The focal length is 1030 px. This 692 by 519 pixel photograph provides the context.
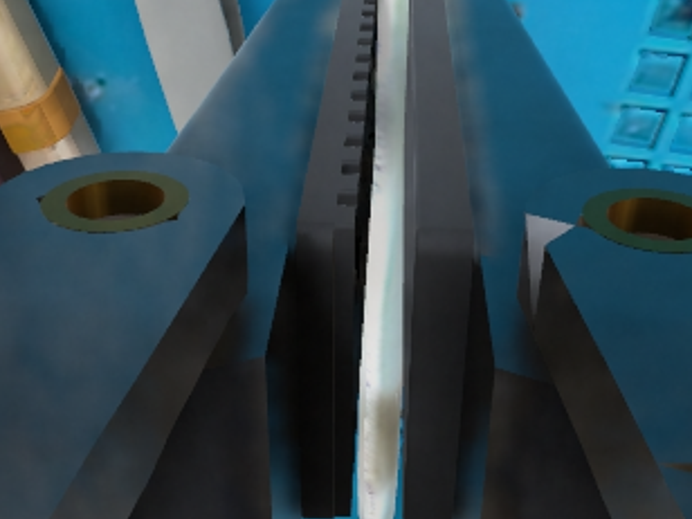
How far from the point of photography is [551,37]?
134mm

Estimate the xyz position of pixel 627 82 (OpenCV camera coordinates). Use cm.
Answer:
(3.7, -2.4, 13.7)

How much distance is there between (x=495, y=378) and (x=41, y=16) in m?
0.112

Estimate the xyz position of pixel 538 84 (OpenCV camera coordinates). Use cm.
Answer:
(1.3, -1.2, 7.1)

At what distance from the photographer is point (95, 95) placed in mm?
143

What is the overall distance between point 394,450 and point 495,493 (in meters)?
0.108

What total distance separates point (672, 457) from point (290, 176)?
33mm

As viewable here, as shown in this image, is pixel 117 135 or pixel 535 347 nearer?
pixel 535 347

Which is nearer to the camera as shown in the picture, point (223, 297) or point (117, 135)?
point (223, 297)

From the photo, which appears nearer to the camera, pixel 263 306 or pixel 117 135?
pixel 263 306

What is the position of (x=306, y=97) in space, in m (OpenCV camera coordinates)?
(-0.003, -0.011, 0.068)

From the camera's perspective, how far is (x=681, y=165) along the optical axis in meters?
0.144

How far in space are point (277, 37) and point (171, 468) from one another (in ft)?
0.149

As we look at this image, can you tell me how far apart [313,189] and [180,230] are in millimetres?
18

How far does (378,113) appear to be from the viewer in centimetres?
11.5

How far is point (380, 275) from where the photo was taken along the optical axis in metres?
0.129

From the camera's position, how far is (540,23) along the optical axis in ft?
0.436

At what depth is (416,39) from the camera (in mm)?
83

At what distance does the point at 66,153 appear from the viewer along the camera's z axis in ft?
0.448

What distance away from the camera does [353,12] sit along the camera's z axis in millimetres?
90
